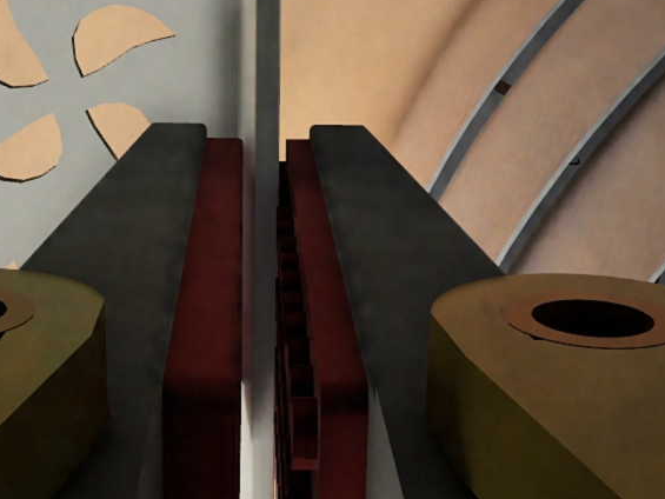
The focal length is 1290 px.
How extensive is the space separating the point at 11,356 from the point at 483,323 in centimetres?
1.5

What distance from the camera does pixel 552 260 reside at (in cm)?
24.3

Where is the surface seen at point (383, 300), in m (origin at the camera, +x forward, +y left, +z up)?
(0.061, -0.002, -0.002)

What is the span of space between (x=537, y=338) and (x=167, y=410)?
17 millimetres

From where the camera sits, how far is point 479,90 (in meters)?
0.303

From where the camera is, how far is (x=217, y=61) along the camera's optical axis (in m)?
0.112

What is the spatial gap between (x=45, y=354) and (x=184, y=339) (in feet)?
0.061

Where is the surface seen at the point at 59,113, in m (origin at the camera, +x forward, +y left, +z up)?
(0.112, 0.024, 0.012)

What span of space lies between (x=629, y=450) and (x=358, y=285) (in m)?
0.031

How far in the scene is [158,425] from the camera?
50mm

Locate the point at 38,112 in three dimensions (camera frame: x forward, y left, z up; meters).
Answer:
(0.112, 0.026, 0.012)

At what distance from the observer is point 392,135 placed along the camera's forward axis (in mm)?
352

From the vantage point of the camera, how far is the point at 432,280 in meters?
0.064

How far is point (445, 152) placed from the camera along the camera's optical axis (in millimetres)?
305

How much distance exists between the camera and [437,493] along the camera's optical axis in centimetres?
4.1

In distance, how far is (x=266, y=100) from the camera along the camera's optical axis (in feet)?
0.290

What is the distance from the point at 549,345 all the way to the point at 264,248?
0.169ft

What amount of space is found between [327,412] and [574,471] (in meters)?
0.020
